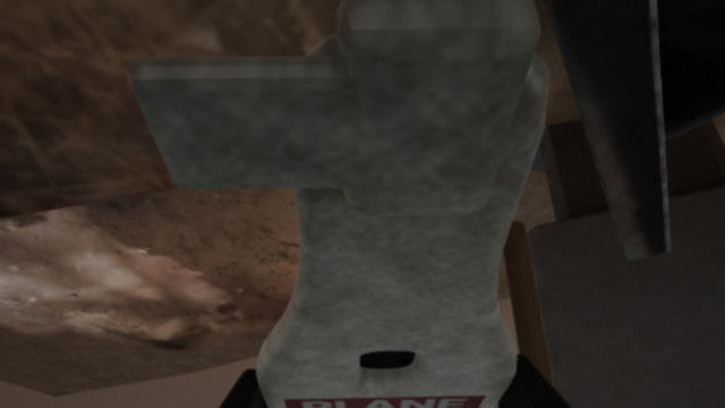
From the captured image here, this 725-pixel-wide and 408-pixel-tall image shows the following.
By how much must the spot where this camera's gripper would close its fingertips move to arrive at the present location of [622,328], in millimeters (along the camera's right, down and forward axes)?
(154, 42, 242)

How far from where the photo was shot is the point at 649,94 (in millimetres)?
70

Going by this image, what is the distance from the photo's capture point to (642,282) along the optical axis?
357 millimetres

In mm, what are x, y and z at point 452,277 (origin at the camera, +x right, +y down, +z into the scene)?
(10, 8, 64)

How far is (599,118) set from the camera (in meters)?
0.074

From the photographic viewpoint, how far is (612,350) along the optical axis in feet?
1.130

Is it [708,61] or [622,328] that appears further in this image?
[622,328]

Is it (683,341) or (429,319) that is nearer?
(429,319)

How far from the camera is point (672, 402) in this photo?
31.8cm

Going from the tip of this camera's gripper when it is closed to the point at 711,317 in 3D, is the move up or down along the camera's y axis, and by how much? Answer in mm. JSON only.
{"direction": "down", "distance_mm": 32}

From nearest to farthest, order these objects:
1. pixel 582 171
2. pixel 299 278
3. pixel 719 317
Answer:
pixel 299 278, pixel 719 317, pixel 582 171

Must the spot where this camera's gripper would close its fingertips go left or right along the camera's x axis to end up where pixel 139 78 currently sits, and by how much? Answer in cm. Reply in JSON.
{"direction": "left", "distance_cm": 1.7}

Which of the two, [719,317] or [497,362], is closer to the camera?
[497,362]

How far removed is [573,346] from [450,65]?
0.359 meters

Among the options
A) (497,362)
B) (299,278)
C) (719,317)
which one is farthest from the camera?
(719,317)

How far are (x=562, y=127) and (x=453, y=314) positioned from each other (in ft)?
1.392

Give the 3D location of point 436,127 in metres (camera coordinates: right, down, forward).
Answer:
(0.005, -0.005, 0.038)

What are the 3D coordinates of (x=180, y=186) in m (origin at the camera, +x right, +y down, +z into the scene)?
(-0.014, -0.001, 0.043)

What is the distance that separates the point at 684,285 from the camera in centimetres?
34.6

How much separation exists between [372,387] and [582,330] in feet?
0.966

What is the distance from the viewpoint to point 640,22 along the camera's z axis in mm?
61

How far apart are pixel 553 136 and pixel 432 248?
17.03 inches

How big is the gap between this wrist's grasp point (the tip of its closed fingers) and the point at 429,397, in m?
0.009

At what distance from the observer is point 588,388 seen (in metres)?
0.339

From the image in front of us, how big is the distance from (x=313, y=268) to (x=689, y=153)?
0.420 m

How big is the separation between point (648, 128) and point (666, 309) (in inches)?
12.32

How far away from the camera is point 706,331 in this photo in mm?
329
